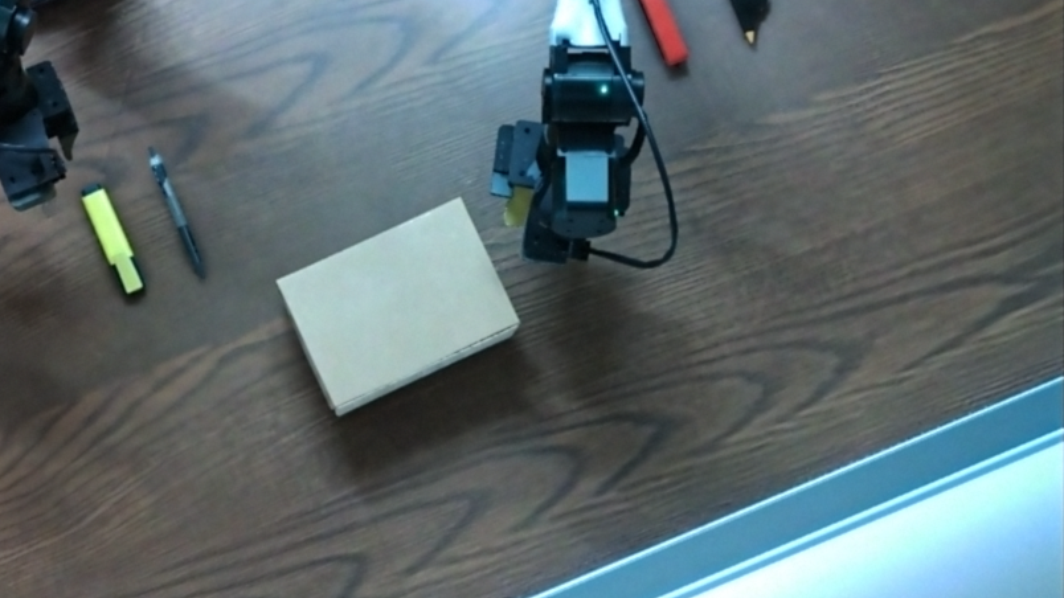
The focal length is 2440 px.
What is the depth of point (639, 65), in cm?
248.6
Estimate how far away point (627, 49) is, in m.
2.072
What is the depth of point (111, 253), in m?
2.444
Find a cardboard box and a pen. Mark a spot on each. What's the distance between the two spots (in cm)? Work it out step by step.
Cardboard box: at (381, 324), depth ~ 234.9 cm
Pen: at (199, 266), depth ~ 244.6 cm
Gap in the image plane ~ 19.2 cm
Depth gap = 244.6 - 234.9 = 9.7 cm
Distance = sqrt(gap in the image plane**2 + depth gap**2) = sqrt(19.2**2 + 9.7**2) = 21.5 cm
